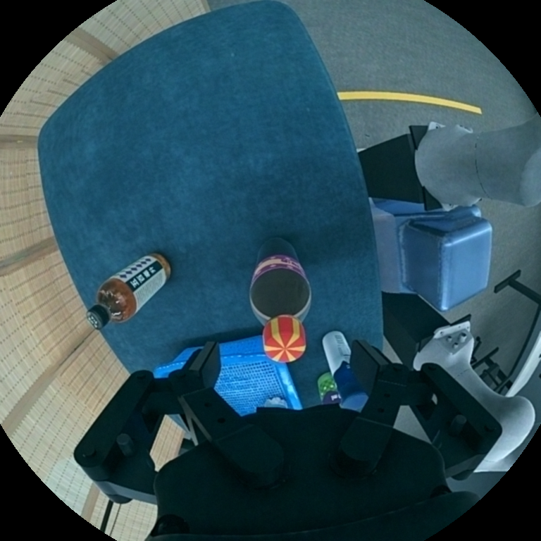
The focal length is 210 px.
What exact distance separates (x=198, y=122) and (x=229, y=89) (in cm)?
8.0

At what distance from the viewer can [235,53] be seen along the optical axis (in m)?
0.237

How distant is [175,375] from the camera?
0.082m

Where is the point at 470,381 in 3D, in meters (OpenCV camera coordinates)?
(0.456, 0.254, 0.288)

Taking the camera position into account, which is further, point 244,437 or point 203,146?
point 203,146

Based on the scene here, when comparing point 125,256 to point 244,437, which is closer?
point 244,437

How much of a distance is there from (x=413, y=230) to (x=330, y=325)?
0.314 m

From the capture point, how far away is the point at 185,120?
0.285 m

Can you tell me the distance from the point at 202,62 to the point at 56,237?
1.728ft

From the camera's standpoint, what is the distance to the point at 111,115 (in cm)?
26.4

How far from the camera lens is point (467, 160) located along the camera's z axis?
0.188m

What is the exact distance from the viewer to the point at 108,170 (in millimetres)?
307

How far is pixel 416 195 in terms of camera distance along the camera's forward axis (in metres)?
0.337

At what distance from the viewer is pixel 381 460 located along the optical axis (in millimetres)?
37

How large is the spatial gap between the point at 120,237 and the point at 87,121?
28.9 cm

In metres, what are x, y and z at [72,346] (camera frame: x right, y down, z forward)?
(-0.979, 0.374, 0.687)

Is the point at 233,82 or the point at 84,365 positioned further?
the point at 84,365

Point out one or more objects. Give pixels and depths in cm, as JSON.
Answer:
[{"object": "brown tea bottle", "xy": [152, 277], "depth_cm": 30.7}, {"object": "cola bottle", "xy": [289, 284], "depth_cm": 18.8}]
